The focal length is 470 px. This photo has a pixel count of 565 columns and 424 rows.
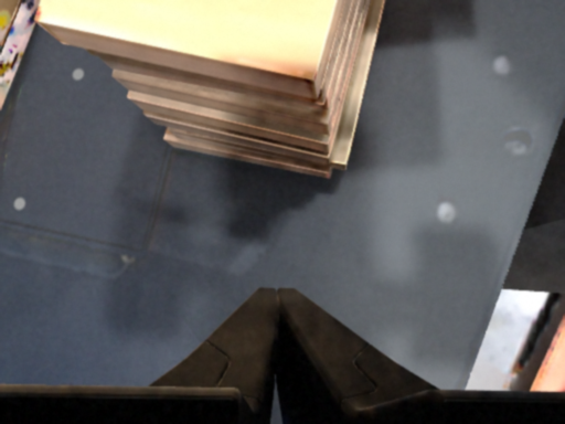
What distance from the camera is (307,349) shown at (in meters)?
0.074

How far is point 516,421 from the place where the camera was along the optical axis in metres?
0.036

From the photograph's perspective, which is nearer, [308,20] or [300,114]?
[308,20]

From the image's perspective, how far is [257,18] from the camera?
5.29 inches

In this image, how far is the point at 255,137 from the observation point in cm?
20.9

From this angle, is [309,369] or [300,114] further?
[300,114]

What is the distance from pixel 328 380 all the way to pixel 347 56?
5.71 inches

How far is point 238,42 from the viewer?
13.4 cm

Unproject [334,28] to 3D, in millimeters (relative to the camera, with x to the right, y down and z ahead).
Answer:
(16, -55, 141)

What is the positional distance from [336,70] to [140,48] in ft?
0.216

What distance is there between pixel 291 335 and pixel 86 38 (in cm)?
11.6

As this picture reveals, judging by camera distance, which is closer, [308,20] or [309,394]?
[309,394]

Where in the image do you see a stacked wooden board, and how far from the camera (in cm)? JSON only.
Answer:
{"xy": [142, 102], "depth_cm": 20.4}

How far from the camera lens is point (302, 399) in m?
0.076

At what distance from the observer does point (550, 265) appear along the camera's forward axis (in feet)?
1.423

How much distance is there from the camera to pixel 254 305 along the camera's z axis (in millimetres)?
93

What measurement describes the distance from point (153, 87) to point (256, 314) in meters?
0.131

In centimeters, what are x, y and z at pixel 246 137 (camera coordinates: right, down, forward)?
(-1.6, -3.3, 21.0)
